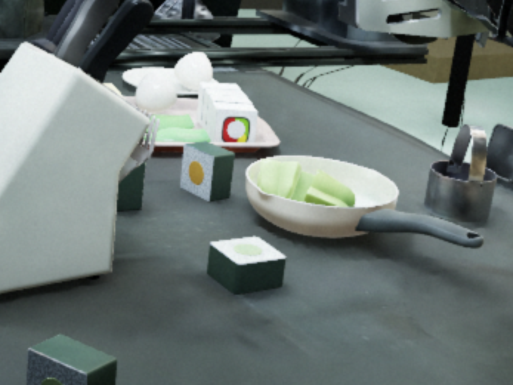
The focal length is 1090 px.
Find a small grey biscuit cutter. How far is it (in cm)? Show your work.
Position in the image: (459, 187)
Opposite edges: (454, 220), (472, 124)
Span in pixels = √((472 - 454)² + (220 - 124)²) = 98 px
Physical span ≈ 7.7 cm
Distance = focal length · physical span / span in pixels = 1090 · 7.7 / 98 = 85.6 cm
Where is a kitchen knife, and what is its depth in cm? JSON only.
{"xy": [98, 12], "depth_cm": 65.0}
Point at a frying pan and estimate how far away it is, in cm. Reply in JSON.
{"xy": [377, 199], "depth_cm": 85.6}
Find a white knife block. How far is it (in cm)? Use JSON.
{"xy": [59, 142], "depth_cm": 62.0}
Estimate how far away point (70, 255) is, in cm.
65.0
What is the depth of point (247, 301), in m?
0.679
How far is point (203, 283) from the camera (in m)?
0.694
